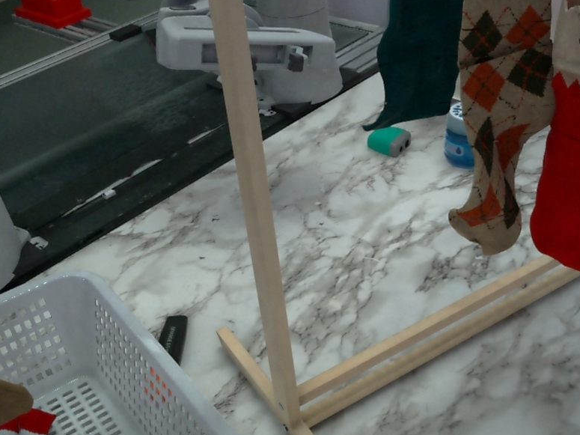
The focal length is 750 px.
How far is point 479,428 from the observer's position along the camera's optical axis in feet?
2.156

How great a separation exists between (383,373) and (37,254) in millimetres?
464

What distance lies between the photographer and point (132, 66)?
1.401 meters

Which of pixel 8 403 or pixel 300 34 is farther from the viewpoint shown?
pixel 300 34

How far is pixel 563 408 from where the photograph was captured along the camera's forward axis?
667mm

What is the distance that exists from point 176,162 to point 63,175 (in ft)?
0.542

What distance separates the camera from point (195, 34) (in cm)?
79.0

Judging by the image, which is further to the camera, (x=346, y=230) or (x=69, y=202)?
(x=69, y=202)

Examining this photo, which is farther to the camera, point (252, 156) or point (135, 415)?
point (135, 415)

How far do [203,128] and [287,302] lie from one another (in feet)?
1.426

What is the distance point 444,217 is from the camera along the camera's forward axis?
0.917 metres

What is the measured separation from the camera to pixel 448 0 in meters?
0.685

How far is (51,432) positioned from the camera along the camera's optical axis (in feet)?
2.273

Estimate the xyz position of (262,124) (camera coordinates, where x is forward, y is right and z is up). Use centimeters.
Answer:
(116.6, -4.3, 14.4)

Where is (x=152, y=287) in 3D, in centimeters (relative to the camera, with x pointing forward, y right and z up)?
(85.9, -15.8, -8.1)

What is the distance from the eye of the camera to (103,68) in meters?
1.406

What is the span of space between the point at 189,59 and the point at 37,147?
48.3 centimetres
